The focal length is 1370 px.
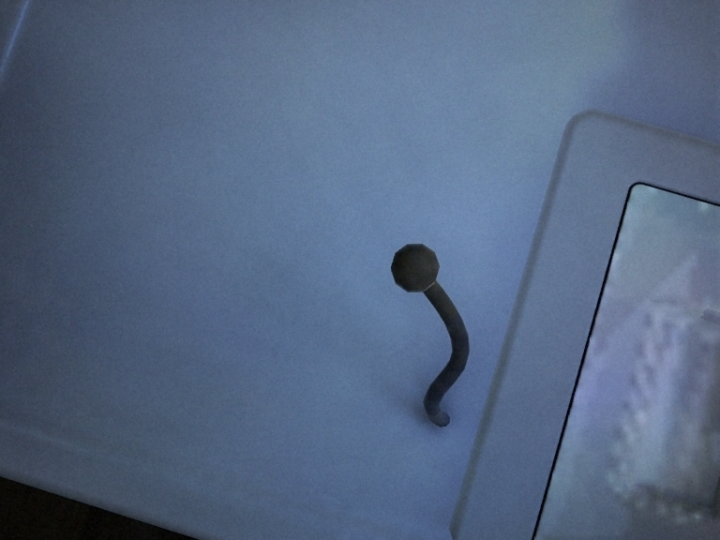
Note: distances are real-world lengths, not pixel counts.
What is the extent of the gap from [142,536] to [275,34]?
0.979 m

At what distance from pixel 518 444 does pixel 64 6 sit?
359 millimetres

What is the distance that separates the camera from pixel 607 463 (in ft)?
2.377

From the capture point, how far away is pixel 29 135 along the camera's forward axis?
773 millimetres

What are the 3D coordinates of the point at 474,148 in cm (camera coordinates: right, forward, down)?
(6.4, 76.6, -6.8)

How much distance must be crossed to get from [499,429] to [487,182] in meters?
0.138

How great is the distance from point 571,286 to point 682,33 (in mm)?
162

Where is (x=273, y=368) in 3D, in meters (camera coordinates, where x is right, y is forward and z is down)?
(-0.047, 0.742, 0.054)

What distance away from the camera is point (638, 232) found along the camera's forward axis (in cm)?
75.0

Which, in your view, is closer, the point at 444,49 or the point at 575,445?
the point at 575,445

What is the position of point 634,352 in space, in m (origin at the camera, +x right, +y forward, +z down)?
(0.147, 0.737, 0.044)

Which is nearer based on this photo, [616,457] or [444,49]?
[616,457]

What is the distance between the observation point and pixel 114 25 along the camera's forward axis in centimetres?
78.6

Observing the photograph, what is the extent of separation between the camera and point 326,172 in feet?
2.509

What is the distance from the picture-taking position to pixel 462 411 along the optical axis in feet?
2.412

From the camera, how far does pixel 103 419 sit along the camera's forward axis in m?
0.739

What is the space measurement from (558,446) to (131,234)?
0.854ft

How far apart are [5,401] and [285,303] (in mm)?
160

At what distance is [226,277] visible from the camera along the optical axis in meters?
0.753

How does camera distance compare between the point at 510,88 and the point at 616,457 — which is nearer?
the point at 616,457

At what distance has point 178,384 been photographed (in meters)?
0.742
